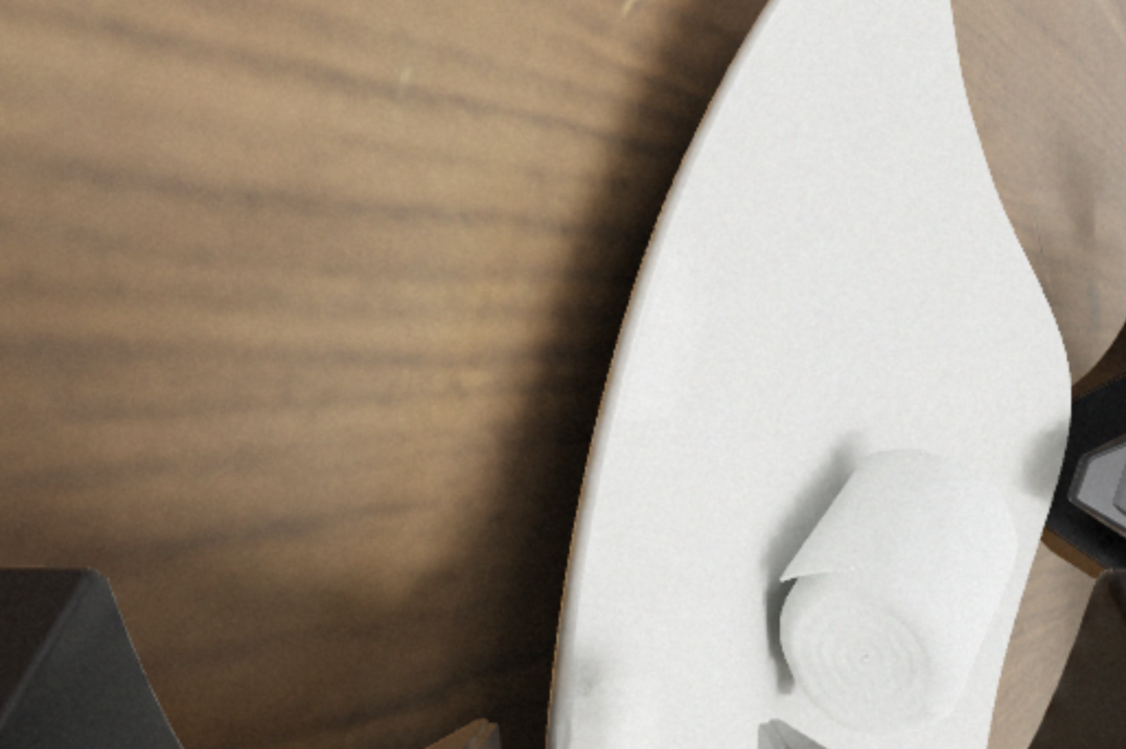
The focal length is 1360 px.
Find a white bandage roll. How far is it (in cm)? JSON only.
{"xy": [844, 625], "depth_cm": 23.0}
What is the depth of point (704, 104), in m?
0.230
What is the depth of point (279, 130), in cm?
14.0
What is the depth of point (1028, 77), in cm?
45.0
